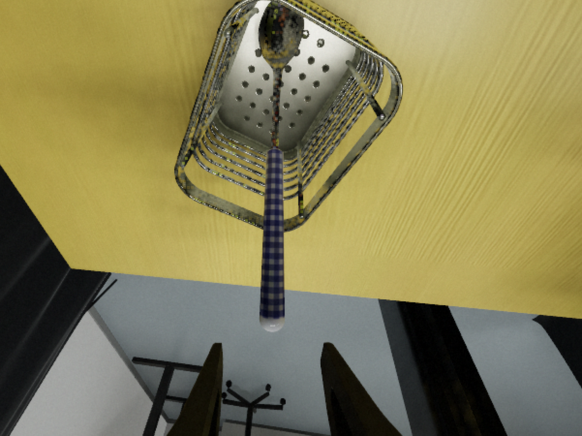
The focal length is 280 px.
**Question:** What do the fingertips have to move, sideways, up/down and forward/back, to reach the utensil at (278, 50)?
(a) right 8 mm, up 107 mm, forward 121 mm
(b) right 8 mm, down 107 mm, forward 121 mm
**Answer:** a

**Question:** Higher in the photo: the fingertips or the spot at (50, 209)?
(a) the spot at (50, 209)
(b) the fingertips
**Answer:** a

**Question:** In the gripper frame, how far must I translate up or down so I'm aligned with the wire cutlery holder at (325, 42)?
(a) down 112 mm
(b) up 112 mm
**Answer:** b

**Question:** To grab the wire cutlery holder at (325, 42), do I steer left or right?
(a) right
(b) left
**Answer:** a

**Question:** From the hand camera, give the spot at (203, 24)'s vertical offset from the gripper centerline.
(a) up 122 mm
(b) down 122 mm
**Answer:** a

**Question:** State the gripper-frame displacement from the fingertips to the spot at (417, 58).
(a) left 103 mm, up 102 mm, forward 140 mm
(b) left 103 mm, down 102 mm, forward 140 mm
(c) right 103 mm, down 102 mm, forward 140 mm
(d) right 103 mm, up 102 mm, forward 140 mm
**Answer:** d

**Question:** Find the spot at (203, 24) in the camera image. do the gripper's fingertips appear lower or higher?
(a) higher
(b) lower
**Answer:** b

